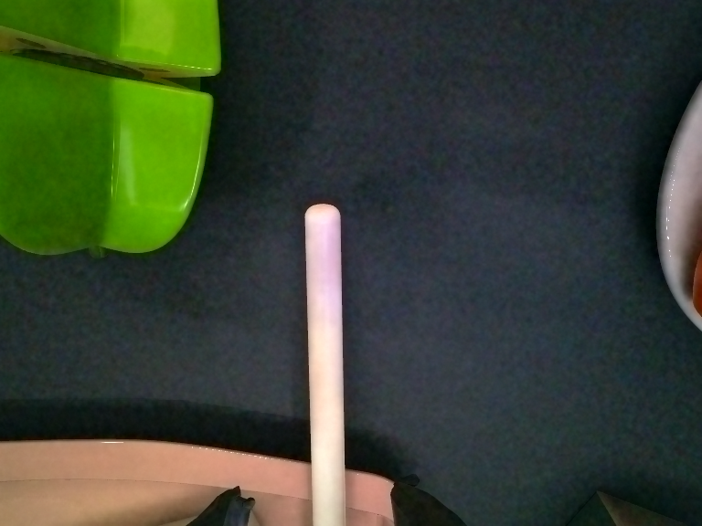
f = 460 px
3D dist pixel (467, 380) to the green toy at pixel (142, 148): 3.9 inches
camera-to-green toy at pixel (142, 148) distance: 2.9 inches
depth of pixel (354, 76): 3.9 inches
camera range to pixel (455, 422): 5.3 inches
